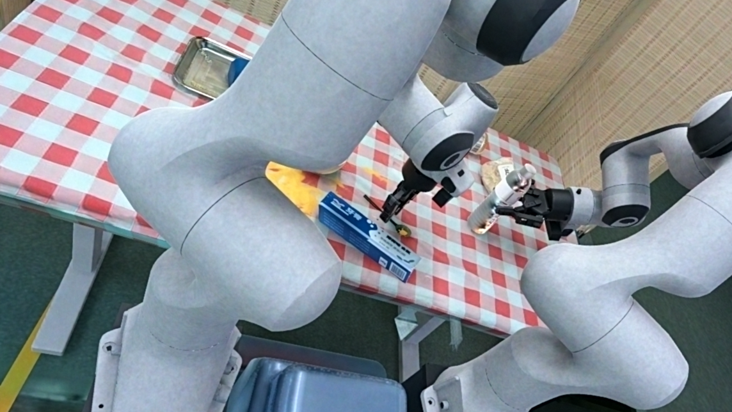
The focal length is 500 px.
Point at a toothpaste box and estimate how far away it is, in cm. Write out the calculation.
Position in the image: (337, 221)
Opposite edges: (319, 202), (412, 270)
Apparent span = sqrt((412 - 319)^2 + (270 - 202)^2) = 115 px
Real span ≈ 22.3 cm
Depth = focal length * real span / apparent span = 500 * 22.3 / 115 = 97.0 cm
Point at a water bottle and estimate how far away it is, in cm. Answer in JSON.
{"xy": [509, 184], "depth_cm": 110.3}
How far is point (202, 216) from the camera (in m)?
0.436
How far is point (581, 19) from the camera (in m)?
1.482
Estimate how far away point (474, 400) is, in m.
0.807
